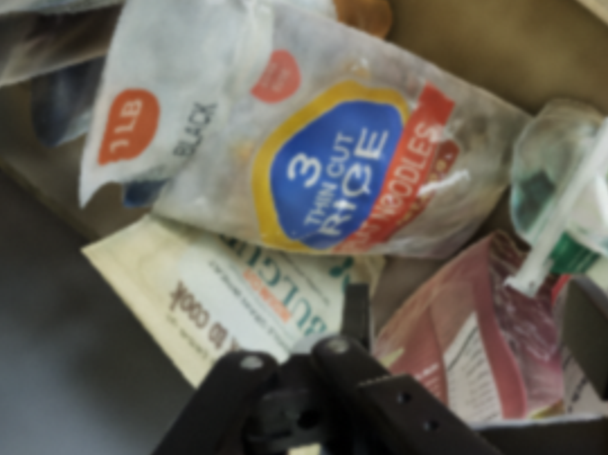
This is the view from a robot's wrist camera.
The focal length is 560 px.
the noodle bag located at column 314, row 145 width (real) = 12.3 centimetres
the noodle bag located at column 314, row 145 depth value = 28.0 centimetres
